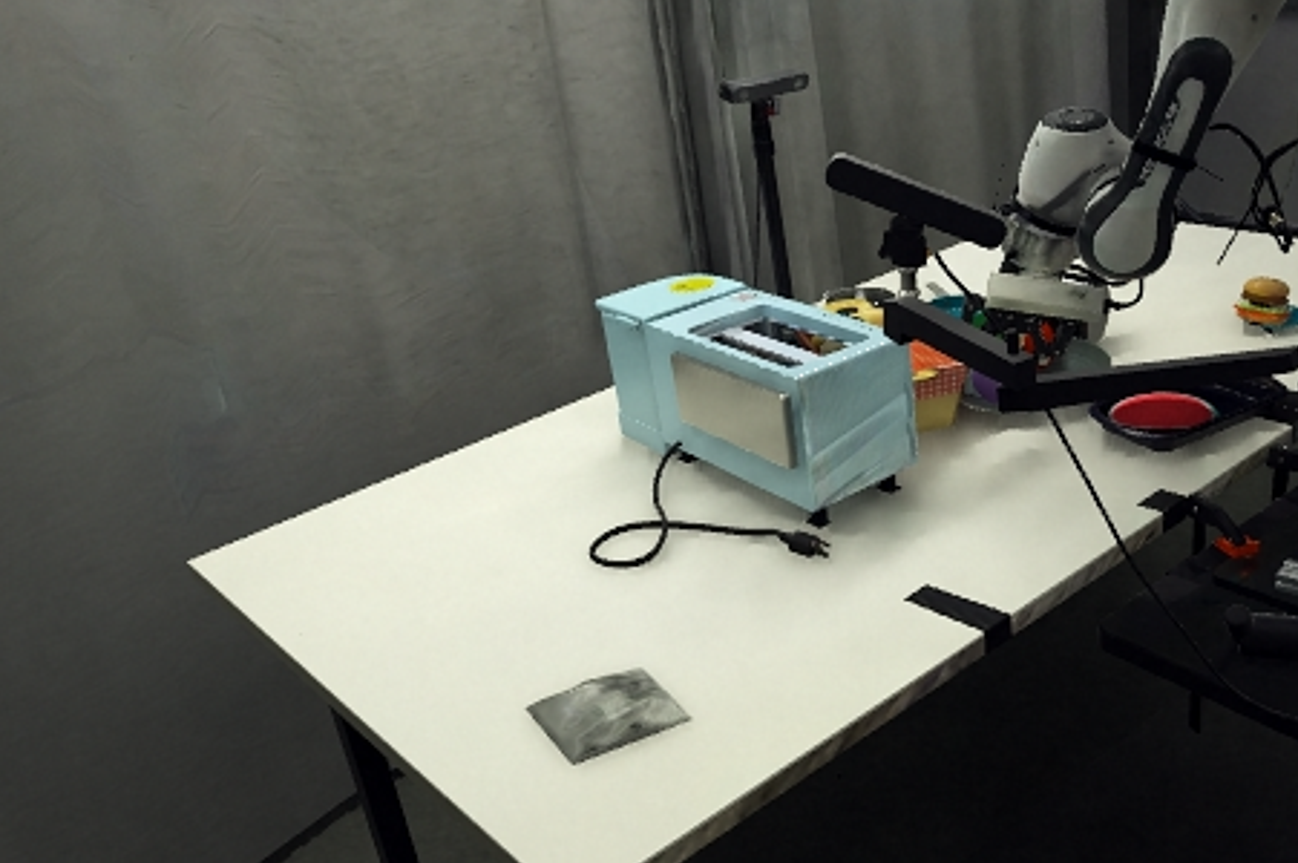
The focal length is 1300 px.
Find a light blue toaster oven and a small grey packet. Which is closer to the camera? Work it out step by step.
Light blue toaster oven: at (715, 358), depth: about 160.0 cm
Small grey packet: at (597, 703), depth: about 128.2 cm
Depths: 128.2 < 160.0
Closer: small grey packet
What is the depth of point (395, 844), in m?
1.919
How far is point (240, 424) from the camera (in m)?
2.110
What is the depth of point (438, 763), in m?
1.254
